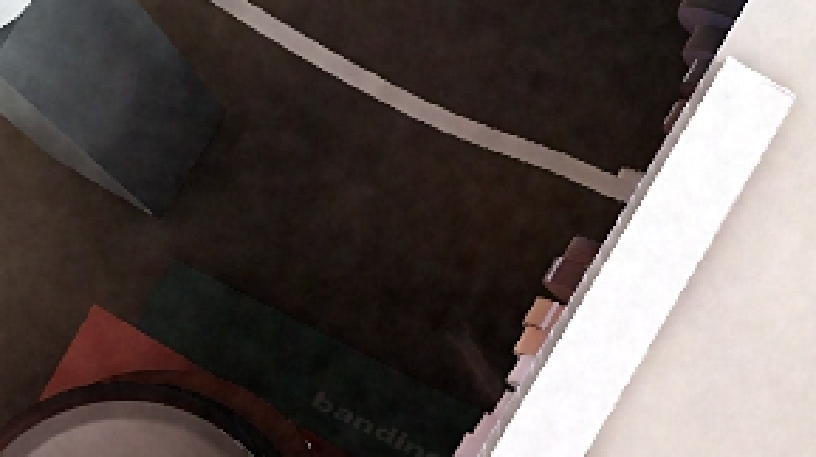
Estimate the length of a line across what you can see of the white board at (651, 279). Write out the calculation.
True size ≈ 5.8 cm
Endpoints: (610, 255), (678, 295)
Apparent size = √((678 − 610)² + (295 − 255)²) = 79 px
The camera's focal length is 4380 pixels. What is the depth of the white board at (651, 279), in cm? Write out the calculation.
Distance from the camera = focal length × true size / apparent size = 4380 × 5.8 / 79 = 321.6 cm
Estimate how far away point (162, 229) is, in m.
4.804
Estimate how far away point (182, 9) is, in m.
4.851
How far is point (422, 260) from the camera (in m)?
4.806
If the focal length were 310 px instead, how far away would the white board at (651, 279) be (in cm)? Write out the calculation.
Distance from the camera = focal length × true size / apparent size = 310 × 5.8 / 79 = 22.8 cm
